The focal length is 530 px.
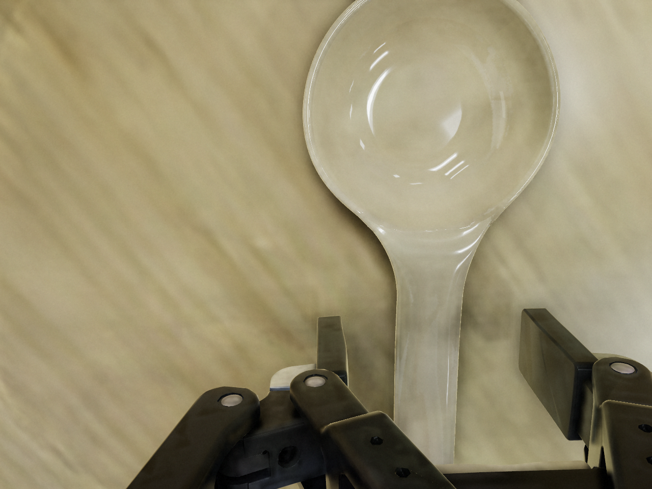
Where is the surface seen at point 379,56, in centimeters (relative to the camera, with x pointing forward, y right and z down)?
(14.7, 1.5, -5.3)

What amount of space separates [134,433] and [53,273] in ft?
0.205

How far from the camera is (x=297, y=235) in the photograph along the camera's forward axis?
0.544 ft

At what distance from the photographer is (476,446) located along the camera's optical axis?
0.612 feet

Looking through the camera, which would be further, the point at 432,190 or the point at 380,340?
the point at 380,340

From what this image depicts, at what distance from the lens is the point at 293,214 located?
0.538ft

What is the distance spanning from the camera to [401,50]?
5.81 inches

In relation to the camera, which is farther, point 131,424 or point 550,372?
point 131,424

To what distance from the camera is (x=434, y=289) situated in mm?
146

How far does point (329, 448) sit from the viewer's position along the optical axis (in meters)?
0.096

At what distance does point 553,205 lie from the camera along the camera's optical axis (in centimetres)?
16.3

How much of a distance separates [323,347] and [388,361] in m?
0.044

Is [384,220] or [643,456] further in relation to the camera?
[384,220]

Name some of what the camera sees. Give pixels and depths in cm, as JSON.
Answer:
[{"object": "beige ladle", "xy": [438, 80], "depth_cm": 15.0}]

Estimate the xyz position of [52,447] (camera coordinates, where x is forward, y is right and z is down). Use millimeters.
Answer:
(187, -97, 72)

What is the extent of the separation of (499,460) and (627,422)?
0.107 m

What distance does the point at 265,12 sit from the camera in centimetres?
14.8

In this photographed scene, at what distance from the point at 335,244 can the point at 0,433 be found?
0.446ft
